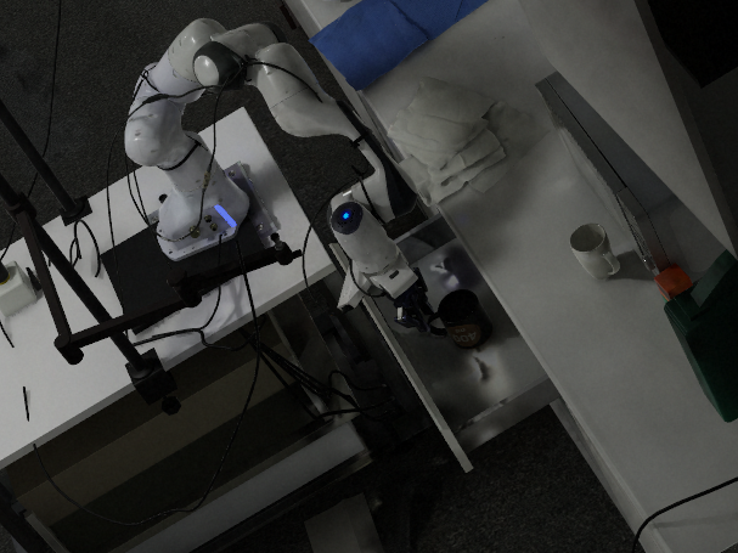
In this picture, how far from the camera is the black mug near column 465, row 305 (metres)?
4.46
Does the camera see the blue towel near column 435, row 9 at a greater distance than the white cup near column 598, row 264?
Yep.
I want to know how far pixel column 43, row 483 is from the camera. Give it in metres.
4.88
